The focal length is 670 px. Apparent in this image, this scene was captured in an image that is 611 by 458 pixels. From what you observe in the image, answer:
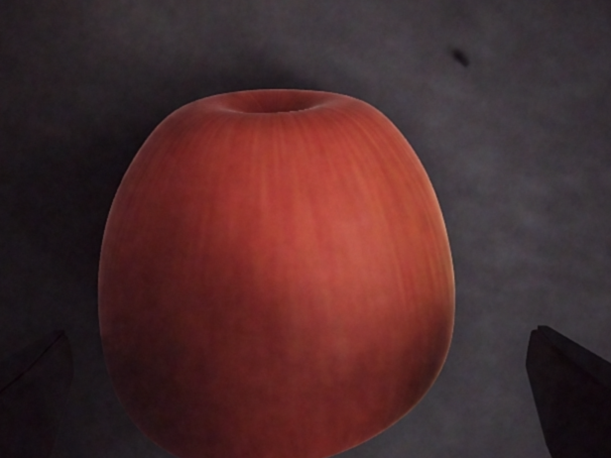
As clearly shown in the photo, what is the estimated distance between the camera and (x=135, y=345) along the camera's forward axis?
0.114m

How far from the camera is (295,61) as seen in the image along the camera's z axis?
175mm

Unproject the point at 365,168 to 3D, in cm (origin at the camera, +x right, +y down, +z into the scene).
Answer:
(1.0, -1.0, 11.3)

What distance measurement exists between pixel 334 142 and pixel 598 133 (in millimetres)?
113

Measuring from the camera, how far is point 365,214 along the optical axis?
110mm

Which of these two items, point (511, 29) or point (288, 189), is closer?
point (288, 189)

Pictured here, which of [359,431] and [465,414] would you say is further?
[465,414]

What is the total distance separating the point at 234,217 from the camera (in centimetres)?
10.7

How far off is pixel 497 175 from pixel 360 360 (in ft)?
0.317

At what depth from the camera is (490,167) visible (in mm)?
186

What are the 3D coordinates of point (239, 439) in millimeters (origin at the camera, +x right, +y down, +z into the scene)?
(-11, 35, 110)

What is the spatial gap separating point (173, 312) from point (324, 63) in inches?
3.63

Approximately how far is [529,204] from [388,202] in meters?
0.090

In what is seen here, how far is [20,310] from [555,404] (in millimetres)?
121

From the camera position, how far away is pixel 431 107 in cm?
18.2

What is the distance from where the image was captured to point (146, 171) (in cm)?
11.9

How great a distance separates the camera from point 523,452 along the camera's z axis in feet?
0.617

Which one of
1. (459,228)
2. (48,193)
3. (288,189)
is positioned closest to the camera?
(288,189)

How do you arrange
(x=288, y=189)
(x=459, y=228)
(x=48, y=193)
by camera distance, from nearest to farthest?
(x=288, y=189) < (x=48, y=193) < (x=459, y=228)

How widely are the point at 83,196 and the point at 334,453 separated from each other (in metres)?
0.089

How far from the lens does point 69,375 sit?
0.126 m

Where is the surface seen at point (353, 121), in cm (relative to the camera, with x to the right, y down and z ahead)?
(0.8, -1.9, 11.8)
